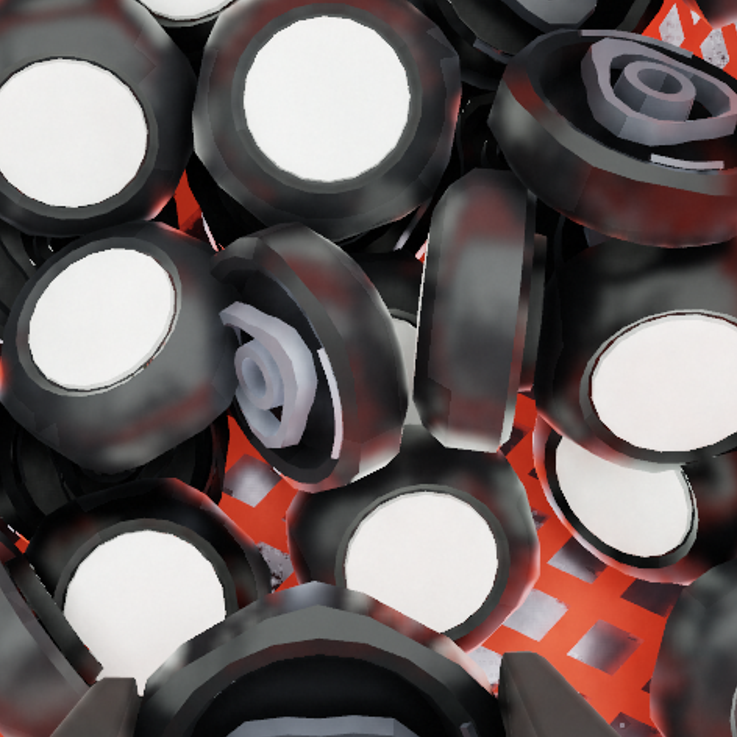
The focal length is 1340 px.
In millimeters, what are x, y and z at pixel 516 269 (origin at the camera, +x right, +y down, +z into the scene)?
(14, -10, 132)

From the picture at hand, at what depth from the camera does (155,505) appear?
0.505ft

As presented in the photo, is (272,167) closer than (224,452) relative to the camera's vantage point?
Yes

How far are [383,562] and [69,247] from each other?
5.3 cm

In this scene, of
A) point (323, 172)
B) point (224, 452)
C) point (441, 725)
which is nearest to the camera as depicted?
point (441, 725)

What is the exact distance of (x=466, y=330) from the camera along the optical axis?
0.436 ft

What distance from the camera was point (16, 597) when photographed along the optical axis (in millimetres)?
141

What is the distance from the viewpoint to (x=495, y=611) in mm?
163

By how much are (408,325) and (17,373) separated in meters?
0.045

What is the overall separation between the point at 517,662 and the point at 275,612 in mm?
19

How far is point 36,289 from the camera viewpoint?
0.514 feet

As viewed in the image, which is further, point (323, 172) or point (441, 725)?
point (323, 172)

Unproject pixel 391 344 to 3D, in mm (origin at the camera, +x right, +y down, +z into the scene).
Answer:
(2, -3, 140)

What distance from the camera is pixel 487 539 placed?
0.160 meters

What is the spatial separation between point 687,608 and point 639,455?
0.018 metres

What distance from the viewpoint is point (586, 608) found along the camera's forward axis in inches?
6.93

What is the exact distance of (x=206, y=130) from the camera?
5.82 inches
